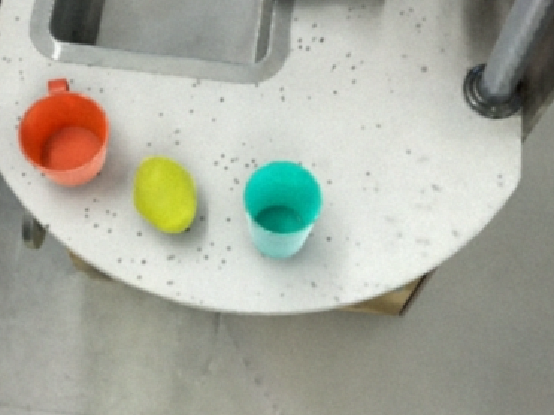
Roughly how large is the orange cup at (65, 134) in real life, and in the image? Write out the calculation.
Actual size ≈ 6.0 cm
Opposite edges: (29, 107), (103, 163)
Size in pixels = √((103 - 29)² + (163 - 107)²) = 93 px
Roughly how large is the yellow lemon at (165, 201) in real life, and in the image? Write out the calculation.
Actual size ≈ 4.8 cm
Opposite edges: (165, 157), (165, 231)
Size in pixels = 231 - 157 = 74 px
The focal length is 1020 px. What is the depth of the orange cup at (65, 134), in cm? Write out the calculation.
Depth = focal length × actual size / size in pixels = 1020 × 6.0 / 93 = 65.8 cm
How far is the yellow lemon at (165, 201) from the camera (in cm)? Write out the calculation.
Depth = focal length × actual size / size in pixels = 1020 × 4.8 / 74 = 66.2 cm
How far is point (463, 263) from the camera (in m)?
1.28
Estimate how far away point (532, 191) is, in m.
1.32
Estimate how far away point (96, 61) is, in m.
0.73
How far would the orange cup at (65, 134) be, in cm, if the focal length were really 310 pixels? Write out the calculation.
Depth = focal length × actual size / size in pixels = 310 × 6.0 / 93 = 20.0 cm
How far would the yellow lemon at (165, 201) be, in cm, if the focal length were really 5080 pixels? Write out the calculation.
Depth = focal length × actual size / size in pixels = 5080 × 4.8 / 74 = 329.5 cm
